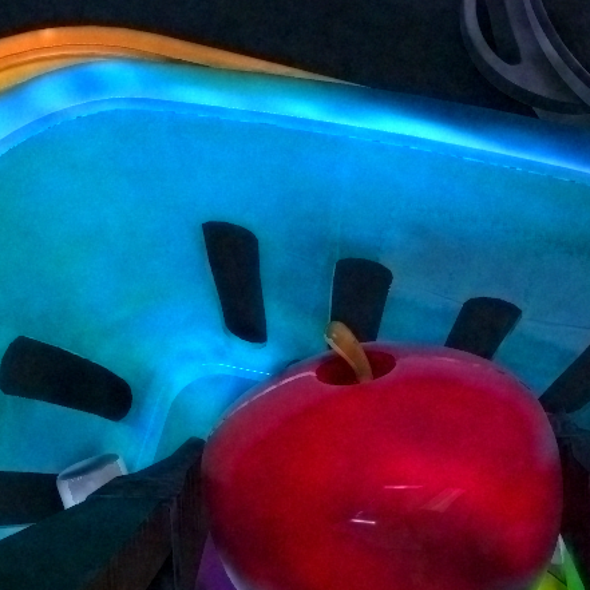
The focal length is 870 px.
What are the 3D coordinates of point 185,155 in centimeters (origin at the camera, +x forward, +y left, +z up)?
(17.4, 2.2, 2.8)

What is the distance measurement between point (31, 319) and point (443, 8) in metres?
0.184

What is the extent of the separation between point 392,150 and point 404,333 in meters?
0.085

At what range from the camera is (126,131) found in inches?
6.62

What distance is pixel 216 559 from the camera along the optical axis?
235 mm

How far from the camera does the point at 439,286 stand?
0.670 feet

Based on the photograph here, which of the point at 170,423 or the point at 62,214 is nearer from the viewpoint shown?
the point at 62,214

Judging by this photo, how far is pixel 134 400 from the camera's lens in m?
0.271

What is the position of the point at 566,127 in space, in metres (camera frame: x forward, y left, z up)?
(0.154, -0.048, 0.029)

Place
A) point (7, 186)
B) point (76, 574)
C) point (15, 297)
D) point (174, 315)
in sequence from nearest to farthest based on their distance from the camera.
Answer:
point (76, 574), point (7, 186), point (15, 297), point (174, 315)

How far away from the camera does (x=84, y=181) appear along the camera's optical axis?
18.0cm

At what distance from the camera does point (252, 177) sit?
0.582 feet

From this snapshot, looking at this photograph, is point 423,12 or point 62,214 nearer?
point 62,214

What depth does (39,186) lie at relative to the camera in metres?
0.175

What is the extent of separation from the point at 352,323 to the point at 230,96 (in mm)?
137

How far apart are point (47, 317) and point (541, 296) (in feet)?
0.379

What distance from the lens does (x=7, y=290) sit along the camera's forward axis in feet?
0.618
